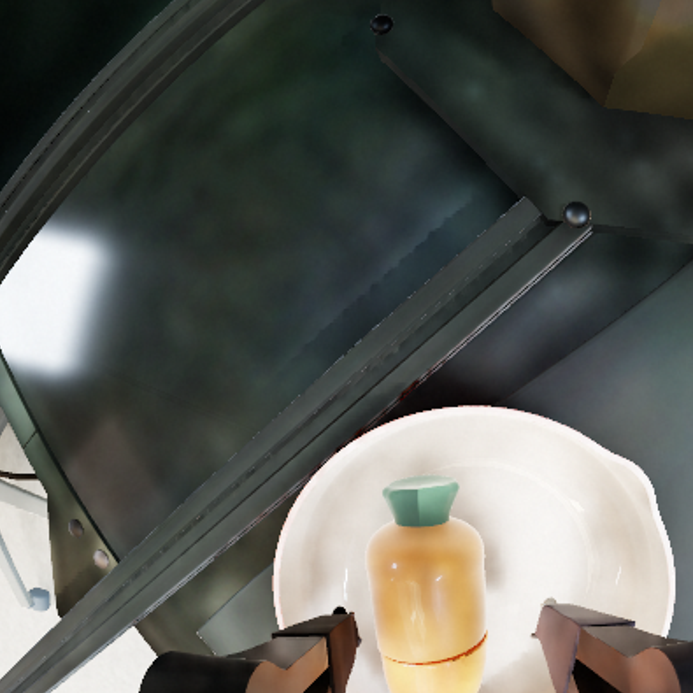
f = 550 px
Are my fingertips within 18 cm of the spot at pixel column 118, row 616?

Yes

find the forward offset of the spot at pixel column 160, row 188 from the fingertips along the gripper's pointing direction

4.5 cm

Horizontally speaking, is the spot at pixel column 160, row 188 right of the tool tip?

No

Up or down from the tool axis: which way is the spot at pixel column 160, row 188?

Up

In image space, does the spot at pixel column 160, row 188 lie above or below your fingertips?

Above

